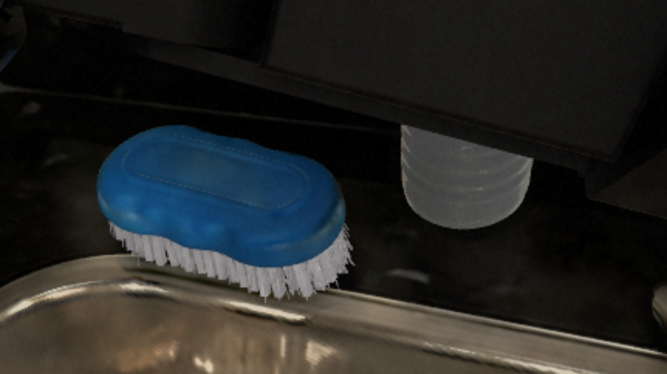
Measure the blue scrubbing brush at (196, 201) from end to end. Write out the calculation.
Physical size ≈ 13.1 cm
Opposite edges: (99, 172), (351, 249)
Size in the image = √((351 - 99)² + (249 - 172)²) = 264 px
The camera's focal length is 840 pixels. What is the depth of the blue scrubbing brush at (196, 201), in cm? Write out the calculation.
Depth = focal length · physical size / size in the image = 840 · 13.1 / 264 = 41.7 cm
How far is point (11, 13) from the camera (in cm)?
25.6
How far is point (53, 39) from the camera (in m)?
0.512
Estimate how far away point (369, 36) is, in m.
0.219
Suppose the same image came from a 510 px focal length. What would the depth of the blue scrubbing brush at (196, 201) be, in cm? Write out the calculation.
Depth = focal length · physical size / size in the image = 510 · 13.1 / 264 = 25.3 cm
